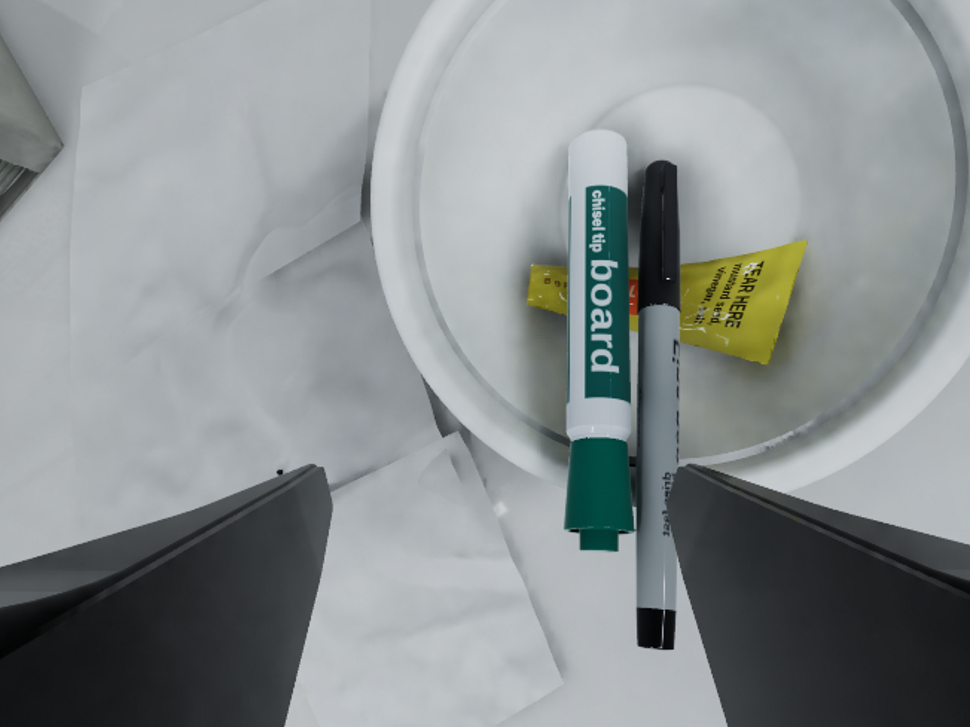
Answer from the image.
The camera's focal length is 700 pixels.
Which way should the end effector shift to line up with the yellow packet at <749, 296>, left or right?
=> right
left or right of the gripper, the green marker at <598, 278>?
=> right
Which of the point at <649, 304> and the gray black pen at <661, 579> sits nearer to my fingertips?
=> the gray black pen at <661, 579>
The distance from the gripper fingertips to the point at <655, 201> is what, in centimeters?
=> 12 cm
Check the distance from my fingertips to the point at <380, 78>. (Unit: centimeters)
=> 25 cm
